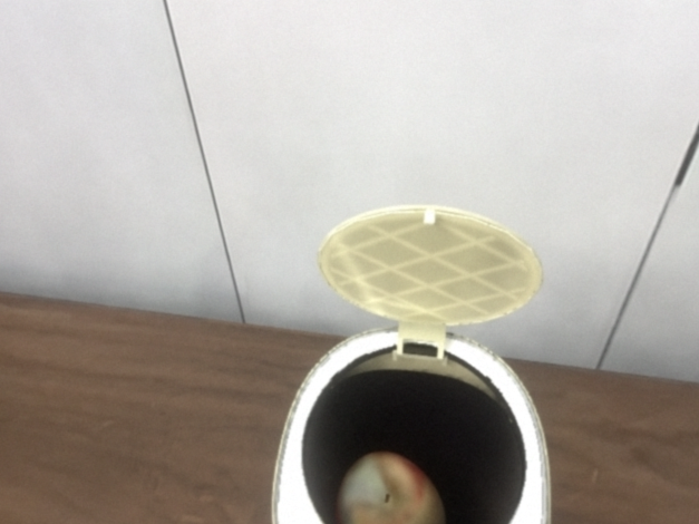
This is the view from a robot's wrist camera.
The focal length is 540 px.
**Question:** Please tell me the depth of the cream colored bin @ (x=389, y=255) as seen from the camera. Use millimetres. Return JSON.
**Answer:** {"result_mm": 232}

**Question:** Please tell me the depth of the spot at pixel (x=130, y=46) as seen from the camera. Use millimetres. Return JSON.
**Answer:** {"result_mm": 445}

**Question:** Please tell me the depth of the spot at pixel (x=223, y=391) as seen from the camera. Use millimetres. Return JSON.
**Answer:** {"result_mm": 451}

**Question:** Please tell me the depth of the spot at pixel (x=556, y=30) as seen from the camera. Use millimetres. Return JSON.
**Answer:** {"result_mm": 359}

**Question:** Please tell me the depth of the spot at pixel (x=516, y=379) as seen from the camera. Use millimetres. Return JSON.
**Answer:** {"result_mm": 271}

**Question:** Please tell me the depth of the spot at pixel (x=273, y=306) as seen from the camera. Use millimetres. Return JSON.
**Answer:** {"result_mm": 623}

